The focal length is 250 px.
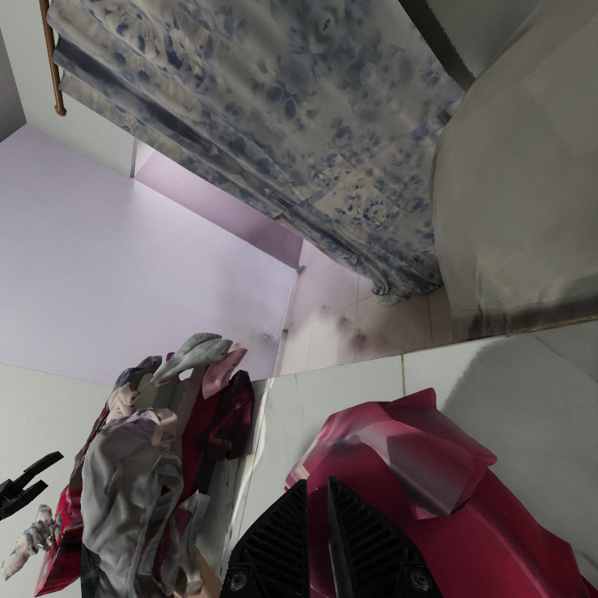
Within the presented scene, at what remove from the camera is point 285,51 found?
83.0 cm

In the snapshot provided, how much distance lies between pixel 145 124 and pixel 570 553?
159.1 centimetres

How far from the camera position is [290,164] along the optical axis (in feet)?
3.747

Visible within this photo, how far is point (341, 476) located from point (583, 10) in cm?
76.6

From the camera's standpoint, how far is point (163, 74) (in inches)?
37.41

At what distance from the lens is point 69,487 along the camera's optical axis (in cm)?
49.2

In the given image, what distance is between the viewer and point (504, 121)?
0.437 metres

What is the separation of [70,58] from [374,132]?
1176 millimetres

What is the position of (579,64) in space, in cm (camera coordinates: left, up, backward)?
(-40.1, 33.5, -35.6)

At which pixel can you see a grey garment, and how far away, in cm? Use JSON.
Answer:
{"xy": [123, 533], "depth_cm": 41.8}

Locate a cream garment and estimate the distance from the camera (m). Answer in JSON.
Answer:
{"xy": [120, 406], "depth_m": 0.509}

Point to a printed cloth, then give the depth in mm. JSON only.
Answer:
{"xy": [27, 543], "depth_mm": 436}

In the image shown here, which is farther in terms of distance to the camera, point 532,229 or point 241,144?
point 241,144

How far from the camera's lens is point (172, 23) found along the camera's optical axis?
79.1 cm

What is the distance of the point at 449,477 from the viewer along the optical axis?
10.8 cm

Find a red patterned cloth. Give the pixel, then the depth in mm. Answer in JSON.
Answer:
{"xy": [60, 573], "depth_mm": 412}

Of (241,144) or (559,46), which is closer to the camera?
(559,46)

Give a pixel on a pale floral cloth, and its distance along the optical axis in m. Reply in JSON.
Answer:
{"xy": [191, 351], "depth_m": 0.676}

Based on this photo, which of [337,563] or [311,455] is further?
[311,455]

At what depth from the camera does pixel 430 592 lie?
68 millimetres

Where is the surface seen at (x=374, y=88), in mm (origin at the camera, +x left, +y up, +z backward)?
(-264, 733, -869)

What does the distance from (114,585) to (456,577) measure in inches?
23.32
